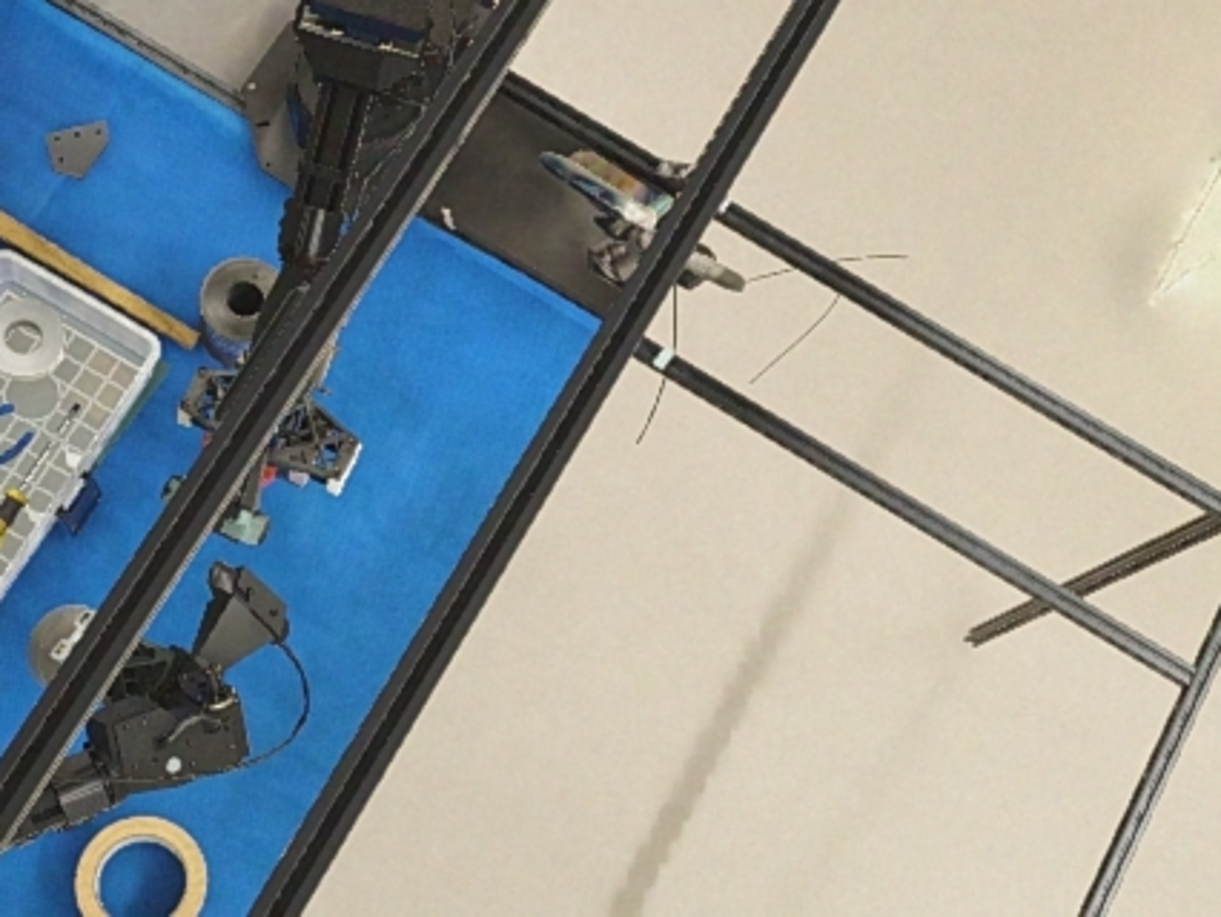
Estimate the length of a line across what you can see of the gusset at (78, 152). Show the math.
Actual span ≈ 5.0 cm
Edge pixels: (52, 158), (105, 147)
Span in the image = sqrt((105 - 52)^2 + (158 - 147)^2) = 54 px
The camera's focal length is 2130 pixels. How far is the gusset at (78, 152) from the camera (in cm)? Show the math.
Depth = focal length * actual span / span in the image = 2130 * 5.0 / 54 = 197.2 cm
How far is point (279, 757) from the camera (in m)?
1.909
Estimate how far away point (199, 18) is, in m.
2.071
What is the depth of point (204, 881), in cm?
182.1
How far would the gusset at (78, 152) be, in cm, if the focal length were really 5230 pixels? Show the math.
Depth = focal length * actual span / span in the image = 5230 * 5.0 / 54 = 484.3 cm
